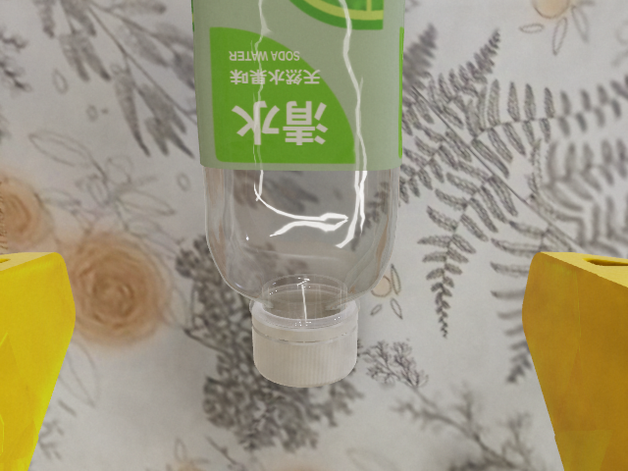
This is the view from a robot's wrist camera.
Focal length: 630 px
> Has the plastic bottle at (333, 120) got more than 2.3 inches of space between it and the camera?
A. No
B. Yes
B.
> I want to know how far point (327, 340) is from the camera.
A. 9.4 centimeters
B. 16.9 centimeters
B.
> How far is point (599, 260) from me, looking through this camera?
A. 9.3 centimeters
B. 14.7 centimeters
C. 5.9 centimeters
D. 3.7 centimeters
A.
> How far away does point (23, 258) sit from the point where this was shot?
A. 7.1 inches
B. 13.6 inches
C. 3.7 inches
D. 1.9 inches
C.
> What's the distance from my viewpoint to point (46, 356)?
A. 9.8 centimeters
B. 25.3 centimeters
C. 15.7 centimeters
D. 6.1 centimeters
A.
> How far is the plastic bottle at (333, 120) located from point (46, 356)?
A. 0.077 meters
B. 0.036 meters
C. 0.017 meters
A.
